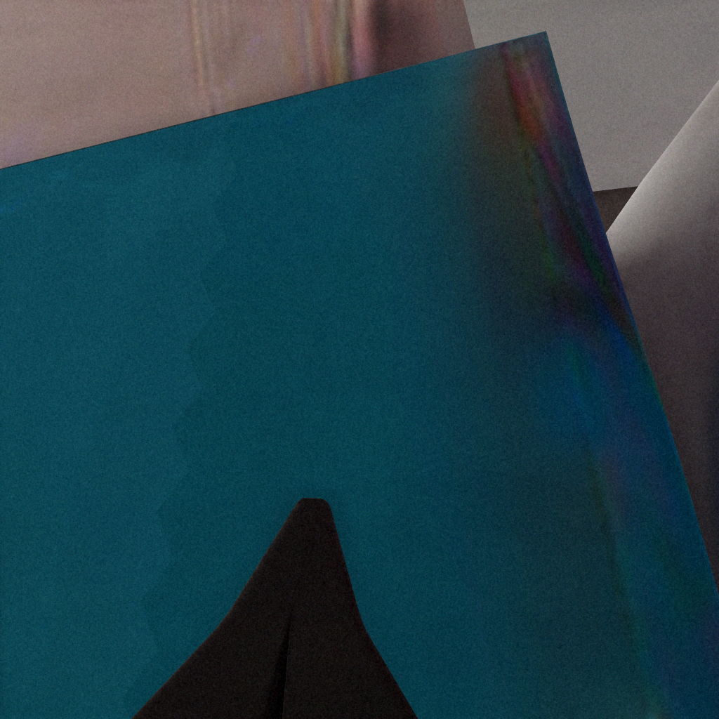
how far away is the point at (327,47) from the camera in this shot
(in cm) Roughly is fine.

16

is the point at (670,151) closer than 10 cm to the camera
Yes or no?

No

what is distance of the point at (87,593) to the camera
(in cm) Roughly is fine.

12

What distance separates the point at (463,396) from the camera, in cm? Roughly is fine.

13

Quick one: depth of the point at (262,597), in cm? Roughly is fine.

7

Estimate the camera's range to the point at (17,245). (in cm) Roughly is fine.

14

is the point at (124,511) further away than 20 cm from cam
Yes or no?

No

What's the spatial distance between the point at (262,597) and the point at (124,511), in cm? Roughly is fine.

7

